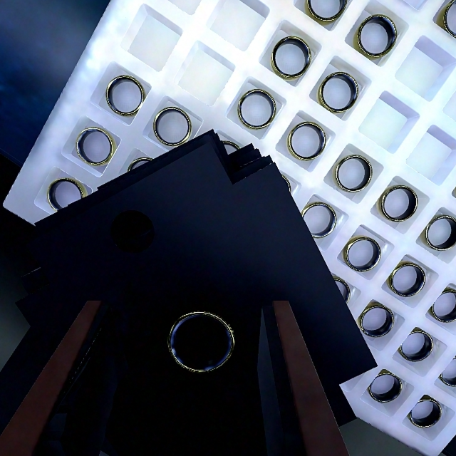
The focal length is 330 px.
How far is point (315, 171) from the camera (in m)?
0.203
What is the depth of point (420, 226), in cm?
20.9
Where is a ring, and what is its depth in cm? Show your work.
Position in the image: (216, 360)
Opposite edges: (200, 303), (200, 373)
Size in the image = 373 - 303 = 70 px
Actual size ≈ 2.4 cm
Distance from the camera = focal length * actual size / size in the image = 330 * 2.4 / 70 = 11.3 cm
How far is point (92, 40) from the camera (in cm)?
19.1
